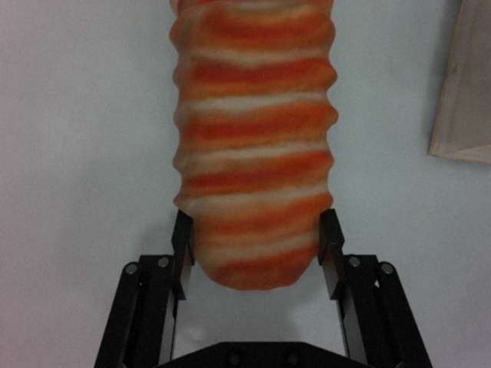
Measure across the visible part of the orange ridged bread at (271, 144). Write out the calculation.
Actual size ≈ 5.9 cm
Edges: (178, 146), (327, 143)
Size in pixels = √((327 - 178)² + (146 - 143)²) = 149 px
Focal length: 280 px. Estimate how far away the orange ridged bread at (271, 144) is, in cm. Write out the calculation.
Distance from the camera = focal length × actual size / size in pixels = 280 × 5.9 / 149 = 11.1 cm
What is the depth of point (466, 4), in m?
0.147
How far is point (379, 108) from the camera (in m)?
0.156
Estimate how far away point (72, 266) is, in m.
0.167
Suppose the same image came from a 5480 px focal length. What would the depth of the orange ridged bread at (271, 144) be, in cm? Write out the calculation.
Distance from the camera = focal length × actual size / size in pixels = 5480 × 5.9 / 149 = 217.0 cm
